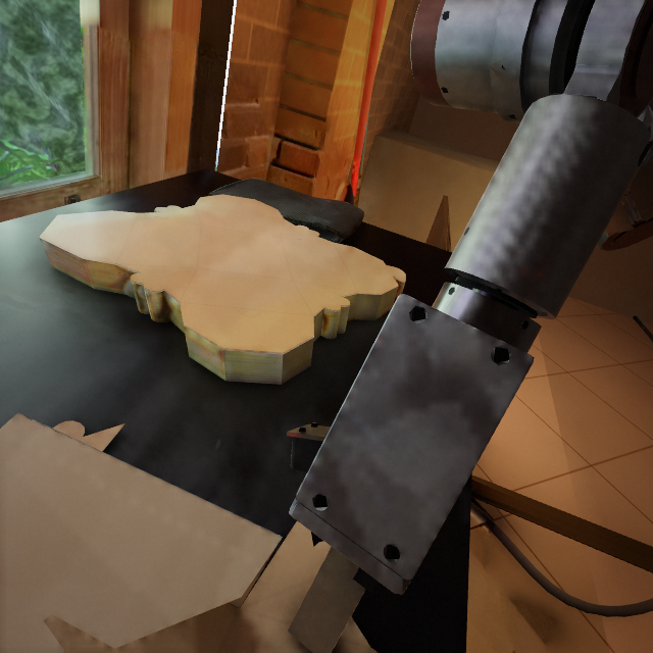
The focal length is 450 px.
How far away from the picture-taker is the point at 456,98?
0.24 meters

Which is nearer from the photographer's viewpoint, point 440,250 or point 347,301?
point 347,301

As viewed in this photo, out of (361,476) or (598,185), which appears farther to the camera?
(598,185)

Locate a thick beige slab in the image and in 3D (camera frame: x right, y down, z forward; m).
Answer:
[220, 280], at (-0.103, -0.045, 0.439)

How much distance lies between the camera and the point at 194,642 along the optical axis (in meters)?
0.21

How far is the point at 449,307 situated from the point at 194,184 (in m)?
0.70

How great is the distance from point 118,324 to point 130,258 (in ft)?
0.23

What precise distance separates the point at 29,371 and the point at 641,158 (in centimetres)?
38.9

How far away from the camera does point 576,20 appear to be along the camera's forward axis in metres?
0.18

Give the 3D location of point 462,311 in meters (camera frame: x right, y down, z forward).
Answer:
(0.056, -0.006, 0.187)

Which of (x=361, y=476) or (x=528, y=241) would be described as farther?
(x=528, y=241)

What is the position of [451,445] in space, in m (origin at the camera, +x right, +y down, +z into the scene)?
(0.037, 0.035, 0.133)

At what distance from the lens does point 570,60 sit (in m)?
0.19

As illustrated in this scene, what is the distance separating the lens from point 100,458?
0.652 feet

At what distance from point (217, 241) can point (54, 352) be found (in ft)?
0.72

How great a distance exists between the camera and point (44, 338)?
1.196 ft

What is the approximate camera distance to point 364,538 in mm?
141

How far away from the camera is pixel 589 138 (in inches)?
6.73
